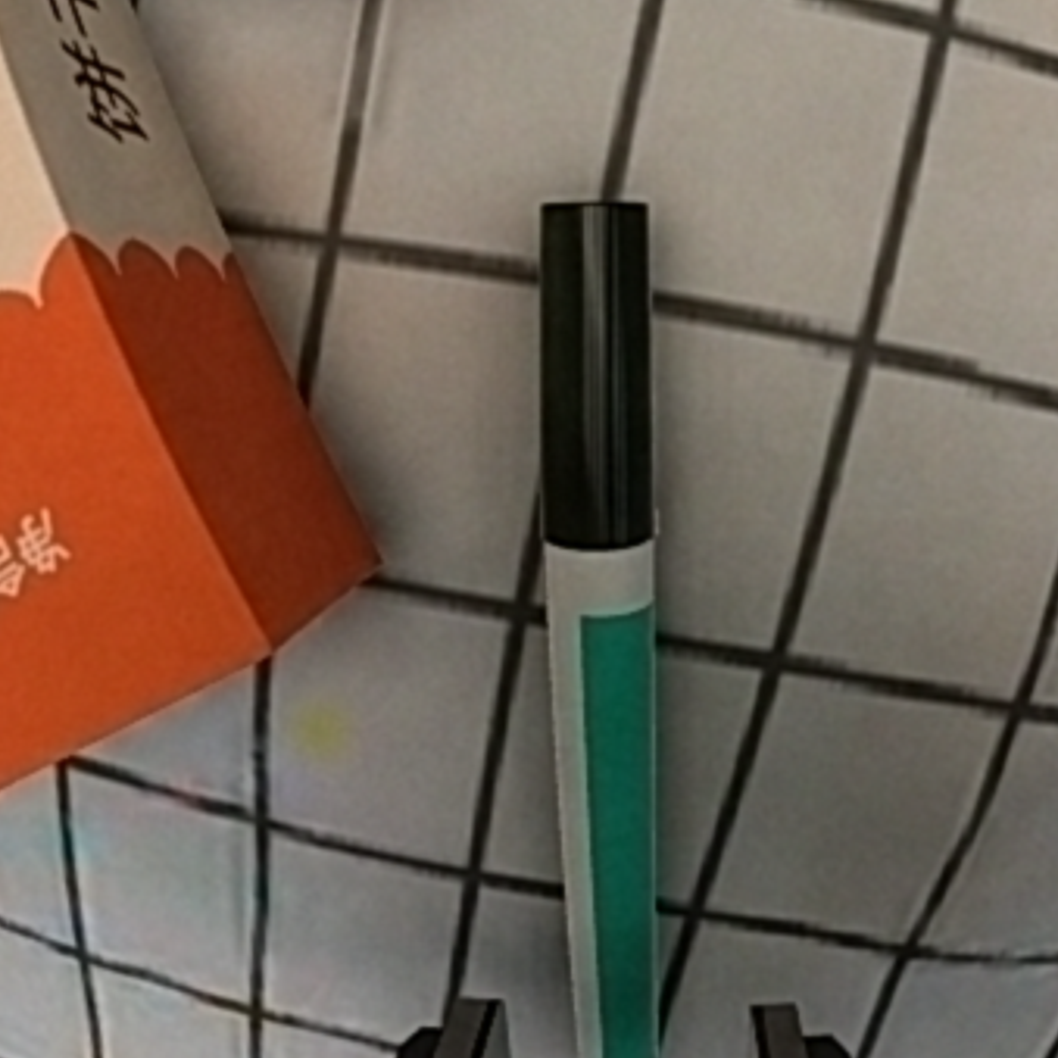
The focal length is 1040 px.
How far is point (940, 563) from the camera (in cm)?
14.8
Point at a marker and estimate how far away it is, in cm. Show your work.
Position in the image: (591, 597)
Edge pixels: (562, 829), (655, 826)
Apparent span = sqrt((655 - 562)^2 + (829 - 826)^2) = 93 px
Actual span ≈ 1.3 cm
Depth = focal length * actual span / apparent span = 1040 * 1.3 / 93 = 14.5 cm
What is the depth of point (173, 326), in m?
0.109
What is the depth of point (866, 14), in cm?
12.9
